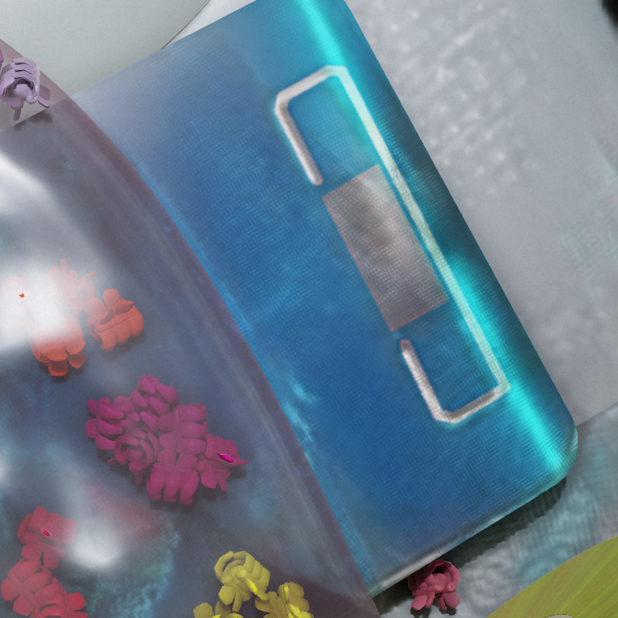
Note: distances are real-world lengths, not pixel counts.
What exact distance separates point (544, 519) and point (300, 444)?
72 millimetres

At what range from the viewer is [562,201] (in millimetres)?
511

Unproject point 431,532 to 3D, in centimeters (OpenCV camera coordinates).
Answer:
(3.0, 5.4, 47.5)

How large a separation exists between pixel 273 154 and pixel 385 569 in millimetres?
103

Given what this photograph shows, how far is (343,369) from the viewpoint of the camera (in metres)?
0.476

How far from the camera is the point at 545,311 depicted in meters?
0.508

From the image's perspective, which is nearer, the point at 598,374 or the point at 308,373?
the point at 308,373

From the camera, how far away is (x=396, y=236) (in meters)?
0.481

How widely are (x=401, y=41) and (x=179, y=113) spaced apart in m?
0.068

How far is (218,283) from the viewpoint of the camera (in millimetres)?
474

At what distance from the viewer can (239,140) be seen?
477mm

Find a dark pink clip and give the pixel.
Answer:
(427, 578)

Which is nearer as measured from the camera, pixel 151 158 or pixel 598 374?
pixel 151 158

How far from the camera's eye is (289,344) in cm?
47.5

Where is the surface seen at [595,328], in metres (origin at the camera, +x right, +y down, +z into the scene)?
(0.074, 0.005, 0.509)

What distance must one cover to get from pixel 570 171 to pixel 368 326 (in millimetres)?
75

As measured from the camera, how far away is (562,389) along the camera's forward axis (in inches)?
19.94
